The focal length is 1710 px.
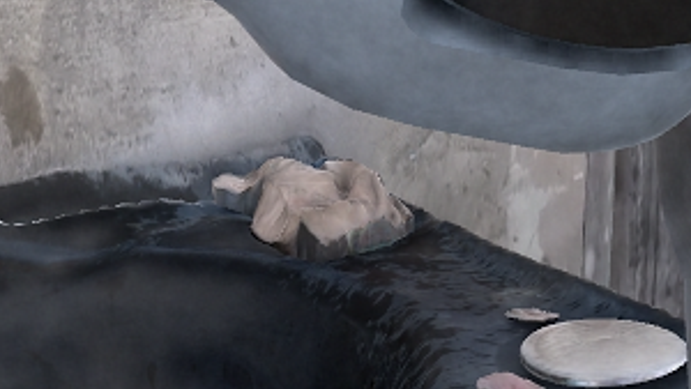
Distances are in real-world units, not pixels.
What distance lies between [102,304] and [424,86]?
0.759 meters

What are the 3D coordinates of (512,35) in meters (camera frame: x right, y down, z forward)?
(0.046, -0.044, 0.486)

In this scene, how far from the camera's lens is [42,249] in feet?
4.015

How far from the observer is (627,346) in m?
0.984

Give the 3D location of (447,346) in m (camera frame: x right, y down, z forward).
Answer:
(0.061, 0.091, 1.032)

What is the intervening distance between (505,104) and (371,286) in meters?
0.654

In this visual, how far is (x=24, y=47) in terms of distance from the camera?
120.6 centimetres

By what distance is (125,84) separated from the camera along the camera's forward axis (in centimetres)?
125.7

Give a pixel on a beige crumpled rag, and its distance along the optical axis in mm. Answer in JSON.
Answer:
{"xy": [344, 206], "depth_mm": 1180}

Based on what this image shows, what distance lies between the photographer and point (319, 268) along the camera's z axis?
3.833 ft

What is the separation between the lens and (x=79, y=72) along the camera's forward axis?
1.235 meters

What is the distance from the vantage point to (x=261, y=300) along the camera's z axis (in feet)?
3.845

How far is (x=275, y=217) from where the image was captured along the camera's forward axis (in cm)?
122.1
